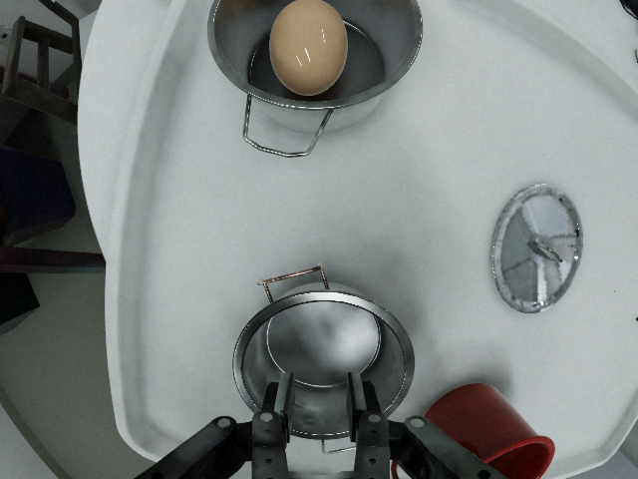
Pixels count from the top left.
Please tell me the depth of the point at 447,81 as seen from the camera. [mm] approx. 170 mm
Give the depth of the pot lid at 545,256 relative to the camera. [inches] approx. 7.2 in
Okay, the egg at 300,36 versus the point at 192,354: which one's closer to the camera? the egg at 300,36
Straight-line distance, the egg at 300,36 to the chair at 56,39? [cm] approx. 79.6 cm
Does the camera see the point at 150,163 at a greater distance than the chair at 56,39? no
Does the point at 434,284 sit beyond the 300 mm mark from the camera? no
